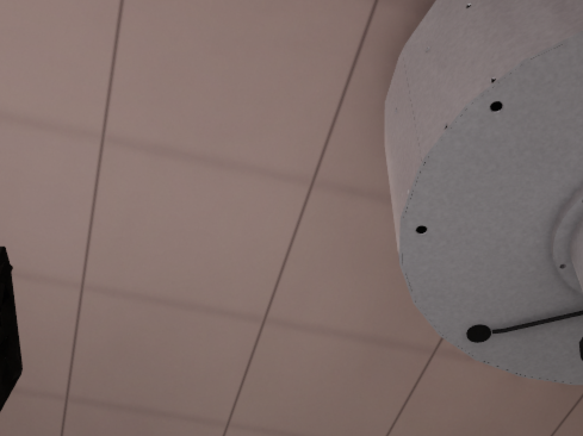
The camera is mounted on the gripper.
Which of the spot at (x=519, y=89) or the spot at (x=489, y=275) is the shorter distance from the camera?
Should be the spot at (x=519, y=89).
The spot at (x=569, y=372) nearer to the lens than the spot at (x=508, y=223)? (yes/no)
no
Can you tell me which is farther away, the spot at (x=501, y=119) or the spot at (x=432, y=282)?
The spot at (x=432, y=282), it's more distant.
